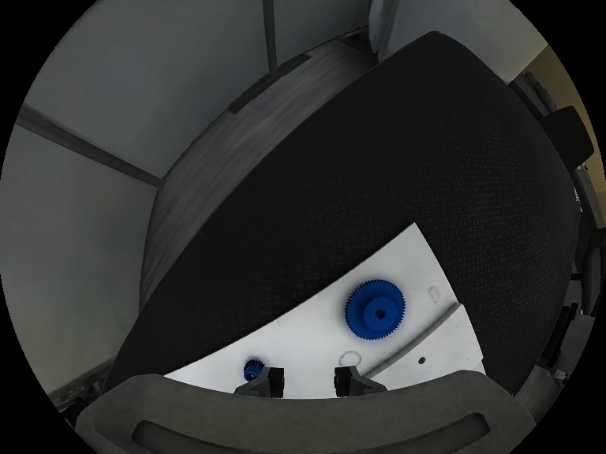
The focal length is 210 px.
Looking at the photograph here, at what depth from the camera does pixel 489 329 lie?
18.9 centimetres

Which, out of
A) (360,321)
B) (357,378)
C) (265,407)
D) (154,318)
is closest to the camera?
(265,407)

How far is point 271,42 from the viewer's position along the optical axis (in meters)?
0.83

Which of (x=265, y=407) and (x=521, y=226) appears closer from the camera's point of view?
(x=265, y=407)

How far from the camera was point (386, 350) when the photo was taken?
18.8 centimetres

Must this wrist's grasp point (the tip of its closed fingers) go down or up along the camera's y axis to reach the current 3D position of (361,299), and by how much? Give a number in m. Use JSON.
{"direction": "up", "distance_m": 0.039}

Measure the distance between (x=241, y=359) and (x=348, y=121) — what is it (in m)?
0.30

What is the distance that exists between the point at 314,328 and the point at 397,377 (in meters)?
0.11

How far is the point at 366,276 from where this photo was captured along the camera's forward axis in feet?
0.66

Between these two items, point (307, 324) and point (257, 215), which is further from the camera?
point (257, 215)

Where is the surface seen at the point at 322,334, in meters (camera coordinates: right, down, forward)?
(0.019, 0.109, 0.193)

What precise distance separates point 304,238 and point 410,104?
23.5 cm

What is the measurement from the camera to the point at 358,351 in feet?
0.62

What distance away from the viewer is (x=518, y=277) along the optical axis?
0.20 metres

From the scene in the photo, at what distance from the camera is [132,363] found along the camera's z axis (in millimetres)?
196

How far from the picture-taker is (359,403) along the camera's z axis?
0.236 feet

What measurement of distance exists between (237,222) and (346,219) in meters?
0.11

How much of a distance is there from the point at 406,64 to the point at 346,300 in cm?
36.6

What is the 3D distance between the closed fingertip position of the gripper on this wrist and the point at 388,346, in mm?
108

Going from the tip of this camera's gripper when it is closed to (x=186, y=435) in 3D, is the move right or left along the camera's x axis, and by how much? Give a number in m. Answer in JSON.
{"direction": "left", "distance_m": 0.050}

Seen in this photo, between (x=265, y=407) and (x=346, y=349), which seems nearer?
(x=265, y=407)

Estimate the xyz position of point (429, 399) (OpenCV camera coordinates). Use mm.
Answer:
(61, 82, 64)

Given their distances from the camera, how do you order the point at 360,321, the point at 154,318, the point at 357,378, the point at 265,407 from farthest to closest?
the point at 154,318, the point at 360,321, the point at 357,378, the point at 265,407

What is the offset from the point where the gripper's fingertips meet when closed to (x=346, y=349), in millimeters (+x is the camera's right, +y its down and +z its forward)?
(41, 19, 63)

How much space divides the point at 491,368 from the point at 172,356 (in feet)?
1.53

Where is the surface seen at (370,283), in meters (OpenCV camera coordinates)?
(0.064, 0.054, 0.190)

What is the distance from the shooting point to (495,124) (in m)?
0.23
